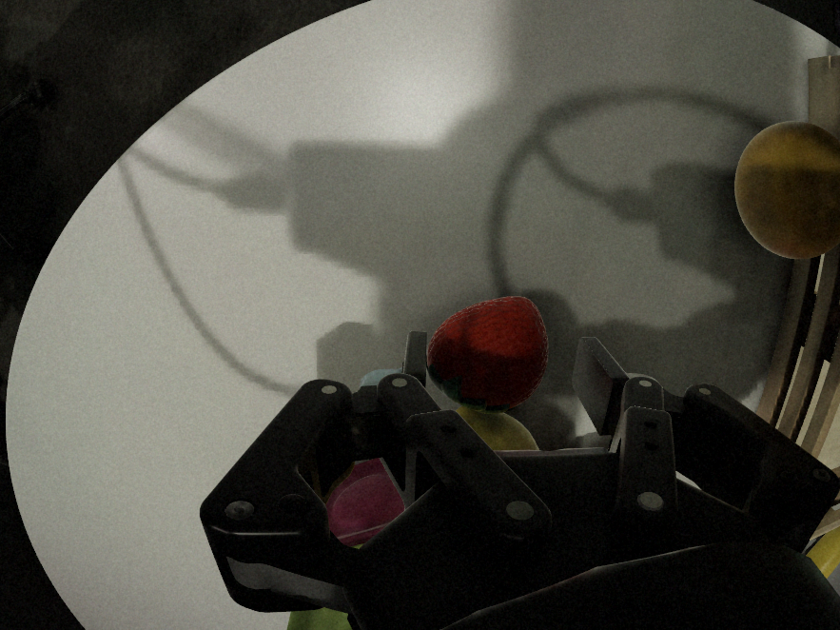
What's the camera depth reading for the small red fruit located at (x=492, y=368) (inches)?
approximately 6.0 inches
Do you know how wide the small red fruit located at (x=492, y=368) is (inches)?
approximately 1.8 inches
